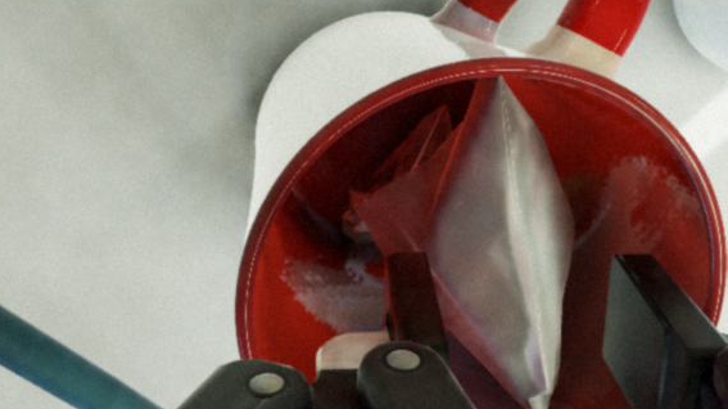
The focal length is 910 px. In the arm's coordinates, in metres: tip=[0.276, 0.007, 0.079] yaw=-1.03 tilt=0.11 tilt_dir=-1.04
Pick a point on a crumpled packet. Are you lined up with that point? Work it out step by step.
Crumpled packet: at (503, 282)
Where the gripper would land: (472, 246)
Gap right in the picture: about 0.005 m
Gap up in the picture: about -0.005 m
Picture right, in the arm's axes = (cos(yaw), sin(yaw)) = (cos(-1.03), sin(-1.03)) = (0.515, -0.857)
Picture up, in the arm's axes = (-sin(yaw), cos(yaw)) = (0.857, 0.515)
Move = gap right * picture right + gap up * picture up = 0.005 * (0.515, -0.857) + (-0.005) * (0.857, 0.515) = (-0.002, -0.007) m
New position = tip + move = (0.276, 0.007) + (-0.002, -0.007) = (0.274, 0.000) m
Distance to move = sqrt((-0.002)^2 + (-0.007)^2) = 0.007 m
Lined up (within 0.02 m)? 0.007 < 0.02, so yes
